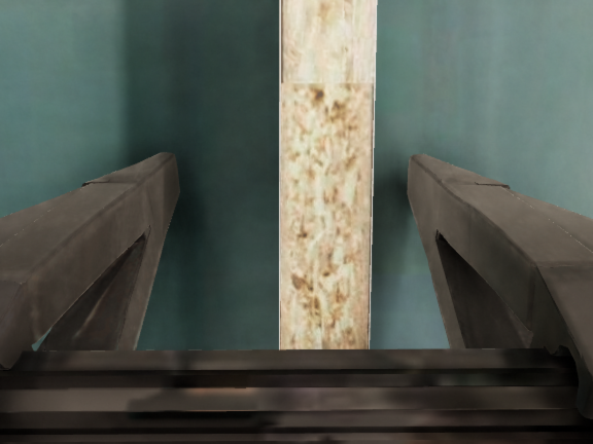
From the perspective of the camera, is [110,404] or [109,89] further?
[109,89]

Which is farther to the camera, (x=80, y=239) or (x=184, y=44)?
(x=184, y=44)

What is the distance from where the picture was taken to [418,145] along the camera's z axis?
17.0 cm

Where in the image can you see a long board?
[319, 274]

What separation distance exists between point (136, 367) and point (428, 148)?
104mm

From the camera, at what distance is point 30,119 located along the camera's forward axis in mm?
170

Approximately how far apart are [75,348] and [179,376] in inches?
1.86

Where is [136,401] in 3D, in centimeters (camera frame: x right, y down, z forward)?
(-2.0, 2.2, 8.5)

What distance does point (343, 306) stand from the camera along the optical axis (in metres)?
0.122

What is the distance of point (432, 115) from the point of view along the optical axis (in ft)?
0.554

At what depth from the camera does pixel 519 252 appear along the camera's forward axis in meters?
0.098

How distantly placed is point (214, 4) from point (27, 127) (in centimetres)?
5.6

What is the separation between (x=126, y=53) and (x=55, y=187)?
38 mm

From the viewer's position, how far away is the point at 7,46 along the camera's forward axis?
16.7cm

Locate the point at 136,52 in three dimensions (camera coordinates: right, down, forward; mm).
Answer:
(-39, -41, 167)

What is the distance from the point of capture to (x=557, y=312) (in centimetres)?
8.6

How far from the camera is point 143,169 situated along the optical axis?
147 millimetres

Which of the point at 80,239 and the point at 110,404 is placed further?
the point at 80,239
